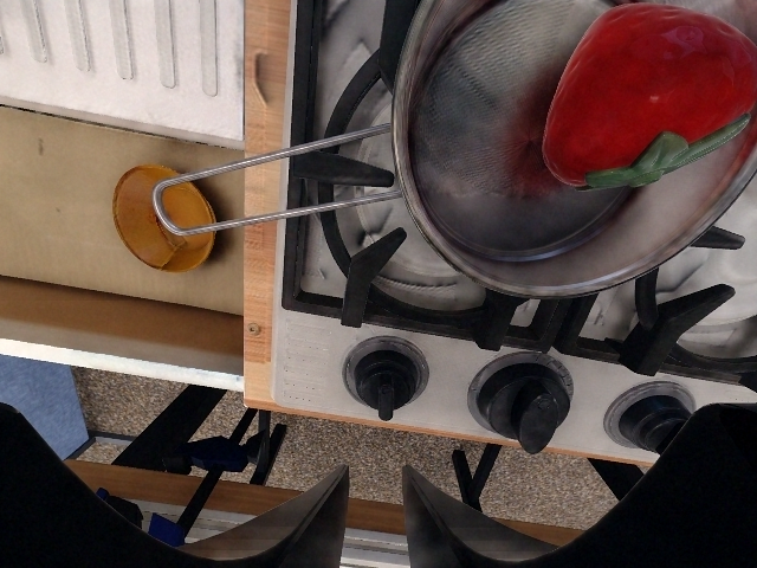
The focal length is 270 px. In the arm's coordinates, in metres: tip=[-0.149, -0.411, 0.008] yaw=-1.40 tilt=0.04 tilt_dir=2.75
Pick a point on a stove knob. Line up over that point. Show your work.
Stove knob: at (381, 385)
Going straight down, the gripper lands at: (378, 399)
Error right in the image ≈ 0.001 m
Error up in the image ≈ 0.014 m
Image right, in the arm's axes = (cos(yaw), sin(yaw)) = (cos(-1.40), sin(-1.40)) = (0.170, -0.985)
Image up, in the arm's axes = (-sin(yaw), cos(yaw)) = (0.985, 0.170)
Move = error right × image right + error up × image up = 0.001 × (0.170, -0.985) + 0.014 × (0.985, 0.170) = (0.014, 0.001) m
Goal = tip + move = (-0.149, -0.411) + (0.014, 0.001) = (-0.135, -0.410) m
Length of the move = √(0.014² + 0.001²) = 0.014 m
Lined up before the move (within 0.02 m)? 0.014 < 0.02, so yes
